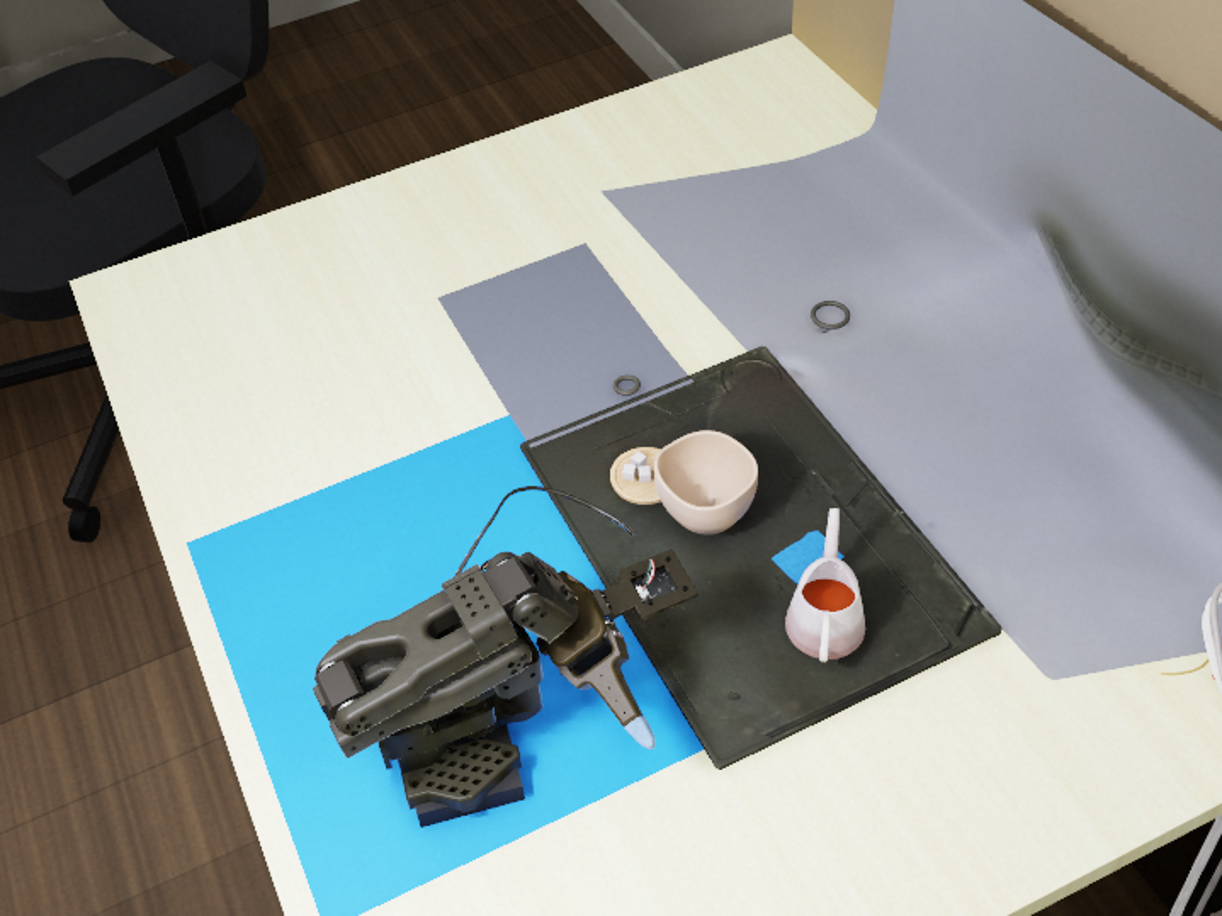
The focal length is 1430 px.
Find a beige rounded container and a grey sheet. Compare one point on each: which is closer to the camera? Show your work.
Beige rounded container: at (706, 473), depth ≈ 122.1 cm
Grey sheet: at (536, 310), depth ≈ 141.8 cm
Comparison: 122.1 < 141.8
Closer: beige rounded container
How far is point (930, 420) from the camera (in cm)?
128.0
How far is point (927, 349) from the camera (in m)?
1.341
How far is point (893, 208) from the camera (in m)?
1.473
